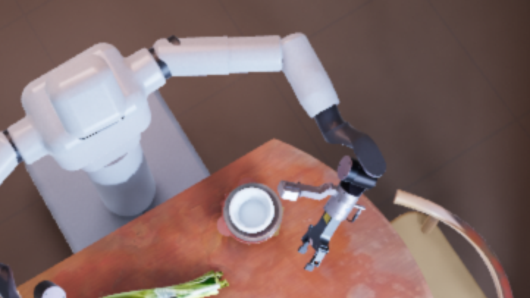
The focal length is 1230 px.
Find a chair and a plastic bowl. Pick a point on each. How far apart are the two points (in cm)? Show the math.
Chair: at (449, 291), depth: about 341.4 cm
Plastic bowl: at (245, 216), depth: about 317.3 cm
Offset in the image plane: about 63.1 cm
Depth offset = 341.4 - 317.3 = 24.1 cm
Straight-line distance = sqrt(offset in the image plane^2 + depth offset^2) = sqrt(63.1^2 + 24.1^2) = 67.5 cm
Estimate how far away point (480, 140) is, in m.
4.012
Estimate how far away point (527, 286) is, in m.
3.838
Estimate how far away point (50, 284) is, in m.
2.799
